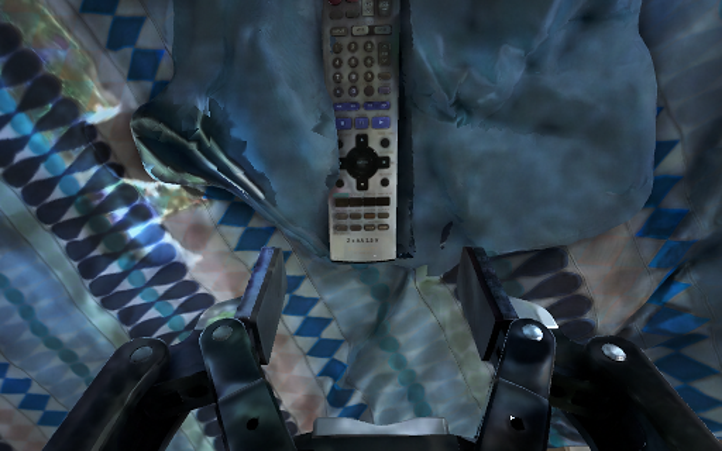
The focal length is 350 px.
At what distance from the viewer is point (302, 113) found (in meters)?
0.22

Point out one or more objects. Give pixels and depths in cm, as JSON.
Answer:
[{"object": "remote control", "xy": [367, 174], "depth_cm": 24.6}]

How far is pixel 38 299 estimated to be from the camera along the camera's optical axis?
0.32 metres

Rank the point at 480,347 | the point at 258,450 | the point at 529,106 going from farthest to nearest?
the point at 529,106
the point at 480,347
the point at 258,450

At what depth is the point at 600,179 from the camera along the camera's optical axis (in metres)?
0.23

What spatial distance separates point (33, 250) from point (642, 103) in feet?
1.58

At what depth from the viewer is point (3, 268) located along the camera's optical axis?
1.023ft

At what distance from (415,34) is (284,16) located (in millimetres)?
80

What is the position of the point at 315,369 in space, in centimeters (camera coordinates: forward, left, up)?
(33.6, 4.5, -14.0)

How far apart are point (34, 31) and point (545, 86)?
35.6 centimetres

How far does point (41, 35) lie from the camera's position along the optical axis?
0.25m

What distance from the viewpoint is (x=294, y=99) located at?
0.21 meters

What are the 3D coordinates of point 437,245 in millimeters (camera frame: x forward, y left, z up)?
(278, -62, -16)

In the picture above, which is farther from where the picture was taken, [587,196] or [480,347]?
[587,196]

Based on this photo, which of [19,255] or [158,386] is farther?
[19,255]

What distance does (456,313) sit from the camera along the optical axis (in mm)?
299

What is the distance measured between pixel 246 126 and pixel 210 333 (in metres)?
0.17

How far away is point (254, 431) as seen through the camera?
6.8cm
